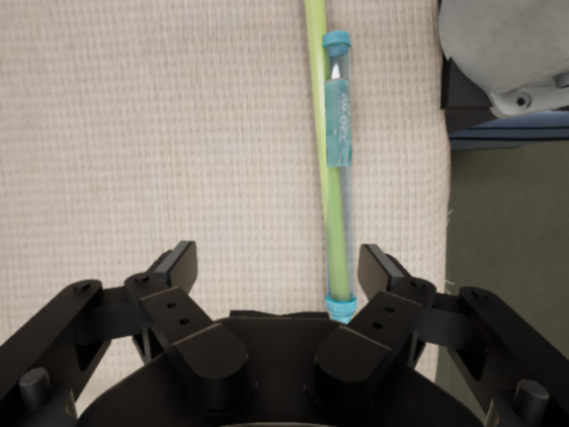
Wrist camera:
<question>Which is closer to the camera if you compare the spot at (409,358) and the spot at (265,233)?
A: the spot at (265,233) B: the spot at (409,358)</question>
<answer>B</answer>
<question>Not the pixel distance, the real one: how far is the spot at (3,188) from the spot at (61,130)?
A: 2.2 inches B: 5.9 inches C: 3.6 inches</question>
<answer>C</answer>
<question>Say the depth of the spot at (495,419).
A: 3.8 inches B: 2.7 inches</question>
<answer>B</answer>
<question>Depth to the spot at (124,348), please.
A: 20.3 inches B: 7.5 inches C: 12.4 inches</question>
<answer>C</answer>
<question>Estimate the distance between the camera and the spot at (3,188).
A: 8.3 inches B: 5.9 inches C: 4.2 inches D: 11.6 inches</question>
<answer>D</answer>
<question>I want to know how far the spot at (61,130) is from the camera.
A: 19.7 inches B: 11.5 inches C: 6.7 inches</question>
<answer>B</answer>
<question>What is the Euclidean distance between the spot at (265,233) and the spot at (409,358)?
A: 9.1 inches B: 18.8 inches</question>
<answer>A</answer>
